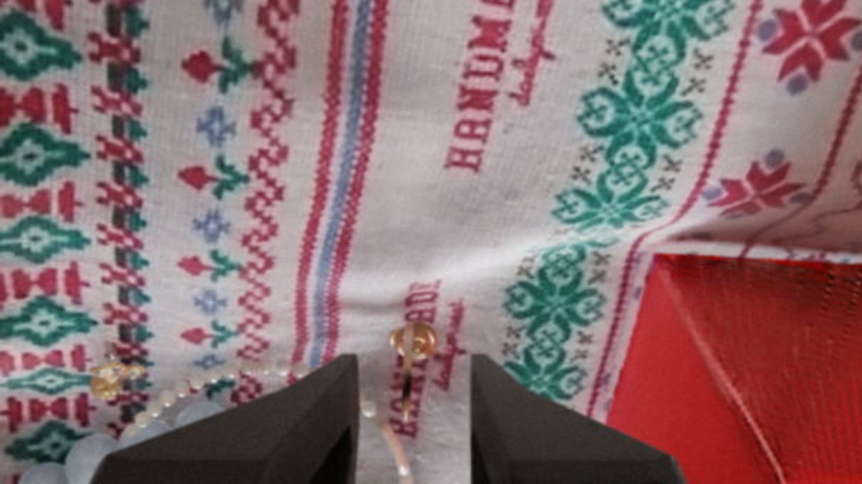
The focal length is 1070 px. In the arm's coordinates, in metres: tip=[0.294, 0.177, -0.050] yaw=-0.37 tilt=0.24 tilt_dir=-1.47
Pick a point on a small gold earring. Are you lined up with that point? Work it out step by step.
Small gold earring: pixel (421, 346)
Where the gripper would land: (409, 338)
Error right in the picture ~ 0.002 m
Error up in the picture ~ -0.005 m
Picture right, in the arm's axes = (cos(yaw), sin(yaw)) = (cos(-0.37), sin(-0.37)) = (0.932, -0.362)
Picture up, in the arm's axes = (-sin(yaw), cos(yaw)) = (0.362, 0.932)
Move = error right * picture right + error up * picture up = 0.002 * (0.932, -0.362) + (-0.005) * (0.362, 0.932) = (0.000, -0.005) m
New position = tip + move = (0.294, 0.177) + (0.000, -0.005) = (0.294, 0.172) m
Length of the move = sqrt(0.000**2 + (-0.005)**2) = 0.005 m
Lined up (within 0.02 m)? 0.005 < 0.02, so yes
